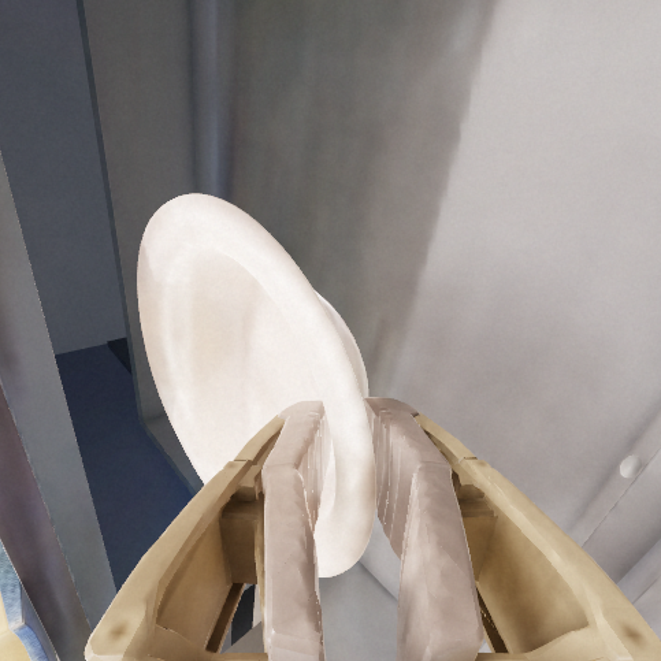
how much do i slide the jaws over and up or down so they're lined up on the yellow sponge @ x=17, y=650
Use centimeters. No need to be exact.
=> 17 centimeters left / 14 centimeters down
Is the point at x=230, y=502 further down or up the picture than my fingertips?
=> down
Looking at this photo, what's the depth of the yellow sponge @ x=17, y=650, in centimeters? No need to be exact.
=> 20 centimeters
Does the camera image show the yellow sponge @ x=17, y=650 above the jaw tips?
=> no
